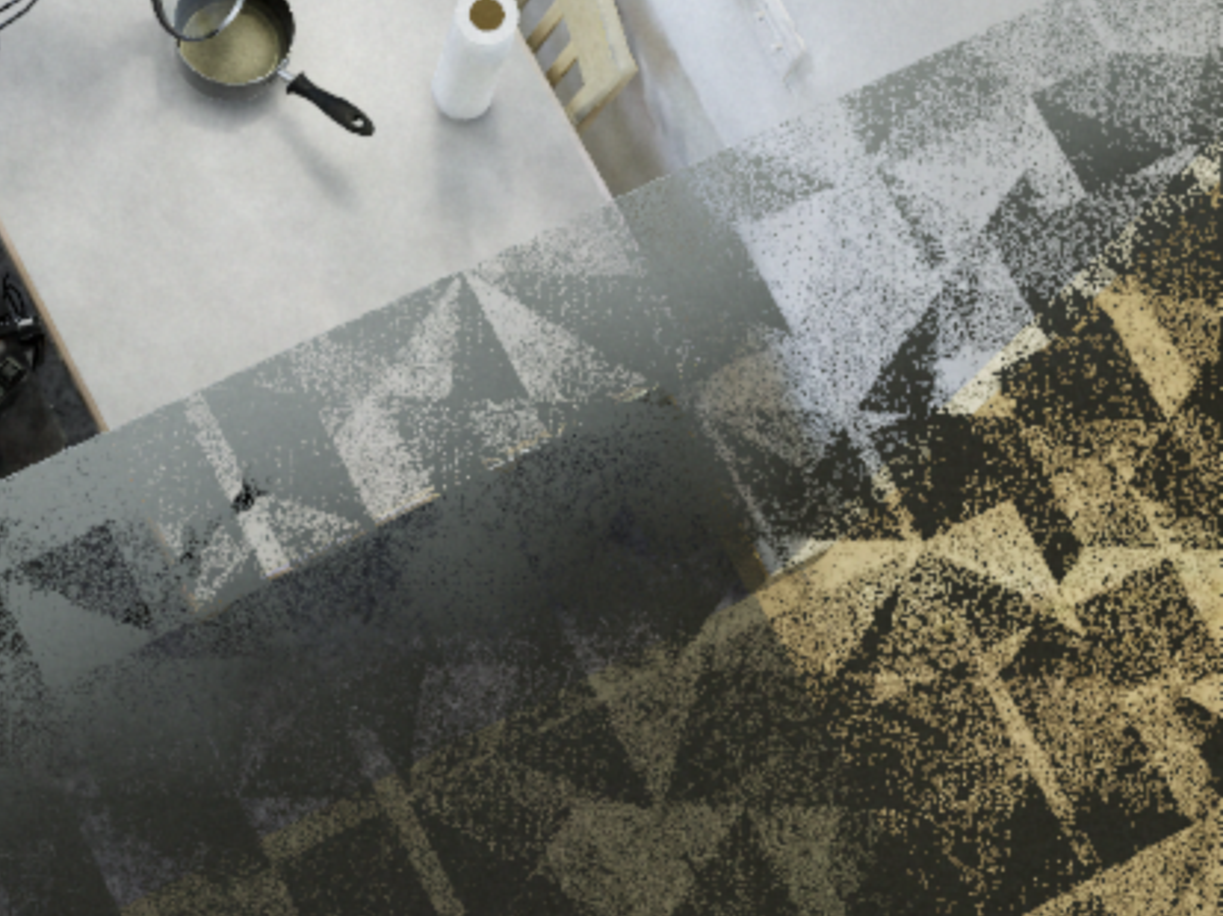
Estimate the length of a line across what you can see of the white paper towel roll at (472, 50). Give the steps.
Physical size ≈ 8.4 cm
Opposite edges: (443, 41), (505, 62)
Size in the image = √((505 − 443)² + (62 − 41)²) = 65 px
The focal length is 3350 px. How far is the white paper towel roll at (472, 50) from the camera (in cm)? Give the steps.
Depth = focal length × physical size ÷ size in the image = 3350 × 8.4 ÷ 65 = 432.9 cm
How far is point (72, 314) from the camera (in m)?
4.37
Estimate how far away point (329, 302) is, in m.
4.42
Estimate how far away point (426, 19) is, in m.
4.55
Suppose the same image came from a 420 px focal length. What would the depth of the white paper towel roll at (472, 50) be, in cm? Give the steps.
Depth = focal length × physical size ÷ size in the image = 420 × 8.4 ÷ 65 = 54.3 cm
